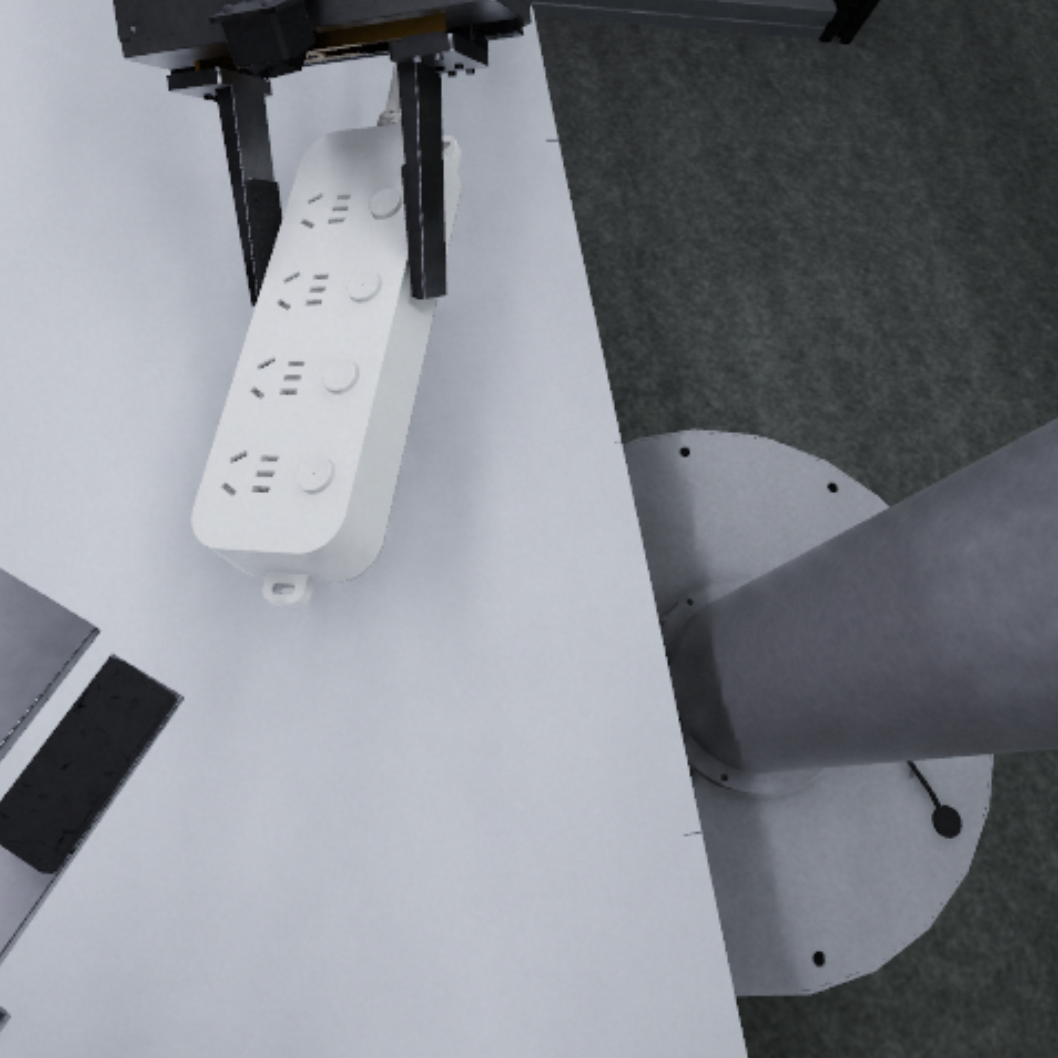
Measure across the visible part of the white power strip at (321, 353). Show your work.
True size ≈ 7.5 cm
Edges: (248, 331), (418, 384)
Size in pixels = √((418 − 248)² + (384 − 331)²) = 178 px
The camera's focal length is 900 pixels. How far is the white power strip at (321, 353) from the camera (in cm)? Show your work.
Distance = focal length × true size ÷ size in pixels = 900 × 7.5 ÷ 178 = 37.9 cm
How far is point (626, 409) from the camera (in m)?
1.23
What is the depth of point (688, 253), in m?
1.35
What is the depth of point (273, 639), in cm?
40.9
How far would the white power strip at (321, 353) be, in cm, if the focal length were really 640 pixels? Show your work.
Distance = focal length × true size ÷ size in pixels = 640 × 7.5 ÷ 178 = 27.0 cm
